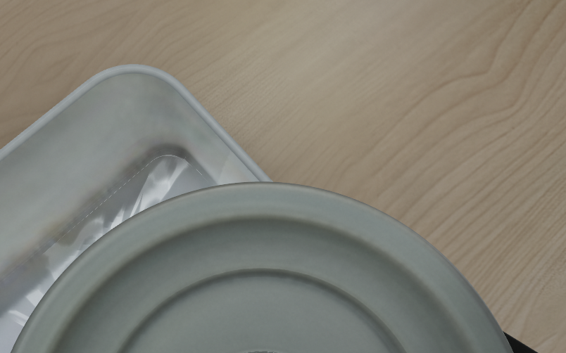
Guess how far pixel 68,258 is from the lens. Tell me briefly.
Around 268 millimeters.
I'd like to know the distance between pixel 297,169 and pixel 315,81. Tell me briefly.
~54 millimeters
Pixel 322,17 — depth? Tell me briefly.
Close to 309 millimeters.
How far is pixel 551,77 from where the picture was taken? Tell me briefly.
309 millimeters from the camera.
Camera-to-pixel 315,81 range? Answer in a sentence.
It's roughly 300 millimeters from the lens.
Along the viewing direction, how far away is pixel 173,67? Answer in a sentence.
That's 297 millimeters.
